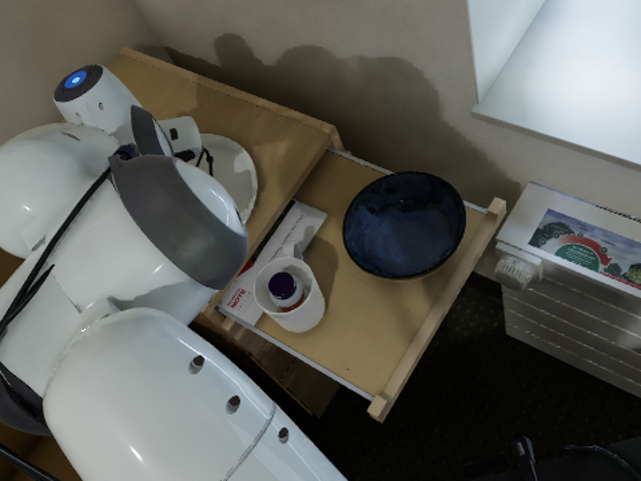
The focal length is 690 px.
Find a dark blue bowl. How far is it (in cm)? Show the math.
Position in the image: (403, 221)
Edge pixels: (342, 226), (465, 226)
Apparent size = 465 - 342 = 123 px
True size ≈ 18.6 cm
Distance = focal length · true size / apparent size = 690 · 18.6 / 123 = 104.3 cm
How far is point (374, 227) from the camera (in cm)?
109.7
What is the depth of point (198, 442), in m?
0.356
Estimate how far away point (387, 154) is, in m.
1.390
